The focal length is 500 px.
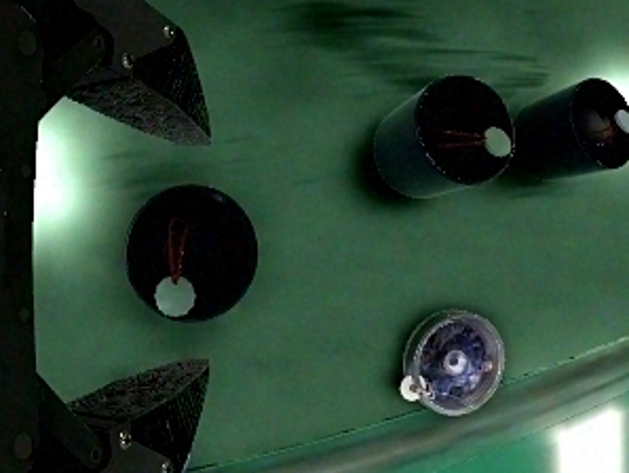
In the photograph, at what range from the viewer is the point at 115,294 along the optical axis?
28.2 cm

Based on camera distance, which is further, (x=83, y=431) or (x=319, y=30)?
(x=319, y=30)

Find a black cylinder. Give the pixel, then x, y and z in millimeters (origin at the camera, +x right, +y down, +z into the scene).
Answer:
[182, 271], at (-64, 16, 238)

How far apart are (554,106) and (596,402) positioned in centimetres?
23.9

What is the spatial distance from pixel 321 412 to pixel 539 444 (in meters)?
0.176

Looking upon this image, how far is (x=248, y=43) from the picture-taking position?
0.305m

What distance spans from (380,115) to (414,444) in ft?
0.722

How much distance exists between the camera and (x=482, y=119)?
0.284 meters

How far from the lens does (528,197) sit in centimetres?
34.3

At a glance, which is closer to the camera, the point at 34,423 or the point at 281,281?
the point at 34,423

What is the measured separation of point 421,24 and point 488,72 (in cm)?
6.2

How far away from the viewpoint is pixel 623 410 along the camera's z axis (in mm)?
353

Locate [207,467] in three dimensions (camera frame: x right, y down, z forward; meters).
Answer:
(-0.070, 0.139, 0.282)

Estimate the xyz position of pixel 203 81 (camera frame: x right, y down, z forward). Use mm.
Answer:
(-70, -96, 298)

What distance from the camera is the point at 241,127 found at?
11.90 inches

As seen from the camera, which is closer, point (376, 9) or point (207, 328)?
point (207, 328)

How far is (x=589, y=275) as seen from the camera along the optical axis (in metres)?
0.354

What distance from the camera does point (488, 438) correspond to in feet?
1.055
